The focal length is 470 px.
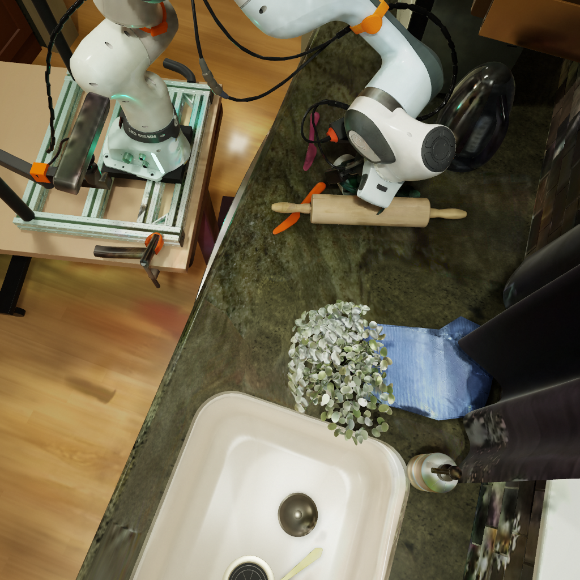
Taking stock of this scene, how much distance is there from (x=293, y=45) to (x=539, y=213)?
1.874 m

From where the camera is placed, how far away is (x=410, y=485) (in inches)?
34.33

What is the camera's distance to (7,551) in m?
1.619

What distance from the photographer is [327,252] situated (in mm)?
1036

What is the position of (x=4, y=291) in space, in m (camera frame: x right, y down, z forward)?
(-1.082, 0.008, 1.799)

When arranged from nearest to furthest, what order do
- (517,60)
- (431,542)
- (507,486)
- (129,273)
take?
1. (507,486)
2. (431,542)
3. (517,60)
4. (129,273)

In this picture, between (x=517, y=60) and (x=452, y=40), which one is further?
(x=517, y=60)

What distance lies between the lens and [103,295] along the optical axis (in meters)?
1.954

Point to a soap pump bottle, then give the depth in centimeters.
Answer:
(424, 465), 78.4 centimeters

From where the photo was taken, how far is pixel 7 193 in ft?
3.512

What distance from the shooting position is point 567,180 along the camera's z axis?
3.136ft

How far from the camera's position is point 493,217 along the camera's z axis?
1.077 m

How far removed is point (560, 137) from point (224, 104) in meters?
1.655

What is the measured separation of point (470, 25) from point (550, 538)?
0.962m

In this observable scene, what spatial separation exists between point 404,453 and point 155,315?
1.303 m

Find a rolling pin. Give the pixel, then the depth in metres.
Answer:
(419, 208), 1.008 metres

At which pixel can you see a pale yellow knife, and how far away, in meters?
(310,559), 1.014 meters

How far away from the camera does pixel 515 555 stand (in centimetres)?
68.6

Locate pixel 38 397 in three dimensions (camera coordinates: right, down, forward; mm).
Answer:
(-956, 408, 1803)

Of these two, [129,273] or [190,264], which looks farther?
[129,273]

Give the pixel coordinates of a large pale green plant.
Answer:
[339, 362]
